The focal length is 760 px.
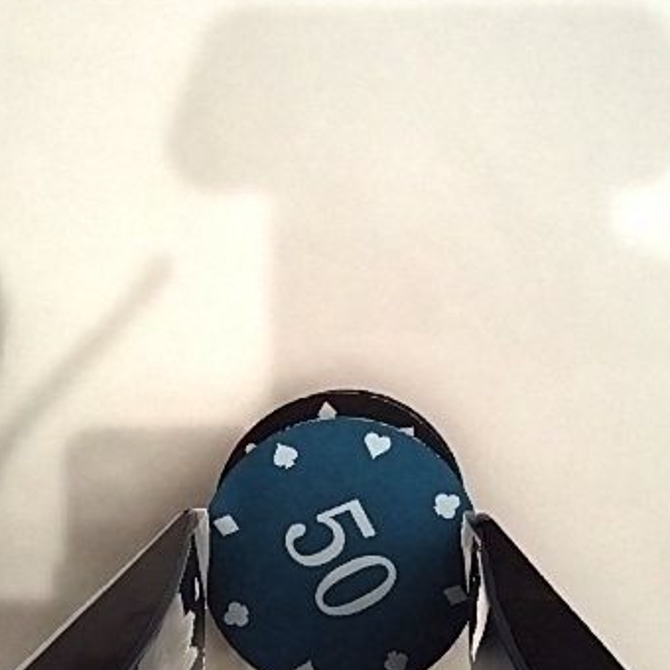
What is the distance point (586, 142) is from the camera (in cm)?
12.3

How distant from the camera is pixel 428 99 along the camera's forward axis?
0.124 meters

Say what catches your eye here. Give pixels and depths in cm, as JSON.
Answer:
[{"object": "blue chip", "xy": [363, 582], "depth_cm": 10.0}]

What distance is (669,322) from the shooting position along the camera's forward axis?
0.122 m

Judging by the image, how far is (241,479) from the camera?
10.1cm

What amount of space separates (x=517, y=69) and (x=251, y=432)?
0.233 feet

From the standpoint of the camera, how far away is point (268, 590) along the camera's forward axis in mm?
101

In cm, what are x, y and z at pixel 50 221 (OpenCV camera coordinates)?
(-4.6, -1.8, 12.6)

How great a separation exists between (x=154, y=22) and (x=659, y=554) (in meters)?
0.119

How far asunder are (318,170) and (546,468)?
6.1 cm

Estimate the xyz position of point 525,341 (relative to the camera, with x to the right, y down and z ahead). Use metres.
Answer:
(0.031, 0.001, 0.123)

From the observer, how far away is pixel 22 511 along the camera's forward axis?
12.6 centimetres

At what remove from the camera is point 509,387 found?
12.3 cm

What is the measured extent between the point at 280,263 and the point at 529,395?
0.151ft

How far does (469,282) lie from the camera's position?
0.404ft
